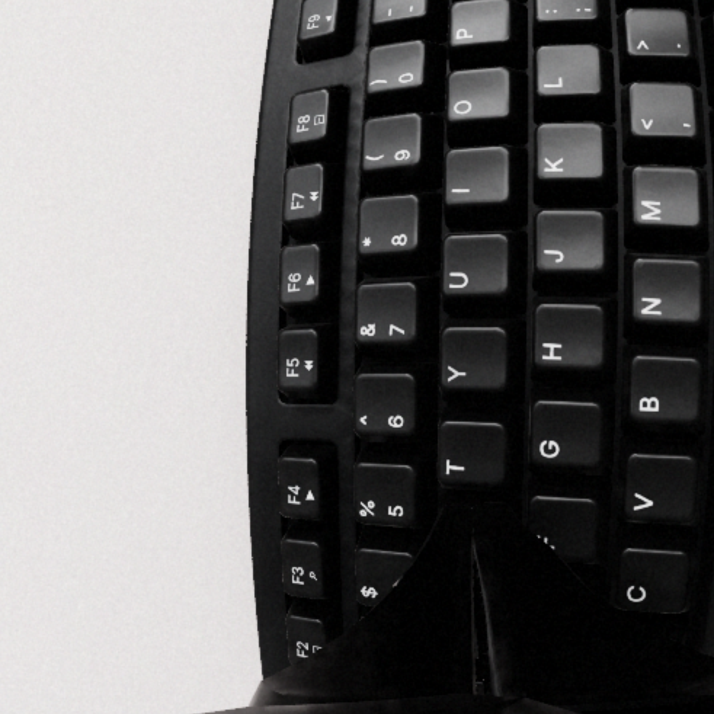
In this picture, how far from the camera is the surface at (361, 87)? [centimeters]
Approx. 14.3 cm
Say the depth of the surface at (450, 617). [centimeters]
Approx. 7.7 cm
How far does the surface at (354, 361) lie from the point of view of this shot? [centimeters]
Approx. 14.1 cm
